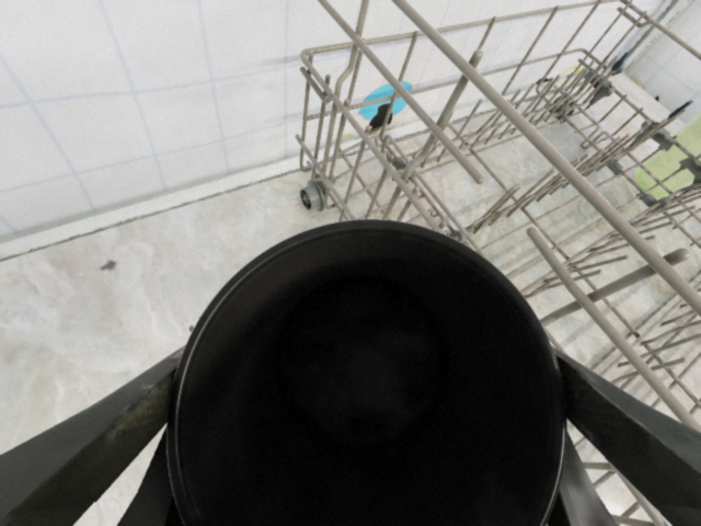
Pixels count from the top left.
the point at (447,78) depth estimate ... 51.8 cm.
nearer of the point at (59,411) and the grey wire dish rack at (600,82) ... The point at (59,411).
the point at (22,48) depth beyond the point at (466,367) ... 11.8 cm.
